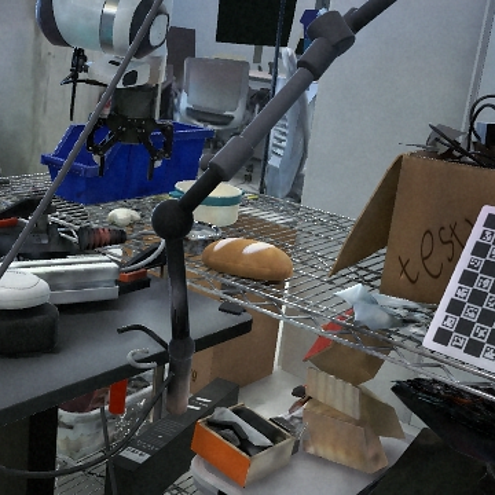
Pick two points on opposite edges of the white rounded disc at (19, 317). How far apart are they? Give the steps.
Real size ≈ 8.2 cm
Endpoints: (19, 269), (19, 354)
Size in pixels = 354 - 269 = 85 px
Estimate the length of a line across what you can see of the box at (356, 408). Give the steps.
Real size ≈ 20.1 cm
Endpoints: (305, 390), (401, 425)
Size in pixels = √((401 - 305)² + (425 - 390)²) = 102 px
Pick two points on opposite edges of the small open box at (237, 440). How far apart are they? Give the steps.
Real size ≈ 16.5 cm
Endpoints: (203, 418), (278, 468)
Size in pixels = √((278 - 203)² + (468 - 418)²) = 90 px
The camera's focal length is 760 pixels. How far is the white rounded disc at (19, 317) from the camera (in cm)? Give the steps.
Depth = focal length × real size / size in pixels = 760 × 8.2 / 85 = 73.3 cm
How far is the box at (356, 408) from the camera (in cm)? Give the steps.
Depth = focal length × real size / size in pixels = 760 × 20.1 / 102 = 149.8 cm
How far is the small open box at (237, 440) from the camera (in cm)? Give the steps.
Depth = focal length × real size / size in pixels = 760 × 16.5 / 90 = 139.3 cm
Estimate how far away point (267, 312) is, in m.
1.06
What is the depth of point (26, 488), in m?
1.03
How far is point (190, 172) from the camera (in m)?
1.64
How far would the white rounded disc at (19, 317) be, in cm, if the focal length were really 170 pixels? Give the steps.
Depth = focal length × real size / size in pixels = 170 × 8.2 / 85 = 16.4 cm
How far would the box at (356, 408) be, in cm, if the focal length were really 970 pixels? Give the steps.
Depth = focal length × real size / size in pixels = 970 × 20.1 / 102 = 191.1 cm
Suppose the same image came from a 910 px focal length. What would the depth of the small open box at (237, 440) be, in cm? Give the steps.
Depth = focal length × real size / size in pixels = 910 × 16.5 / 90 = 166.8 cm
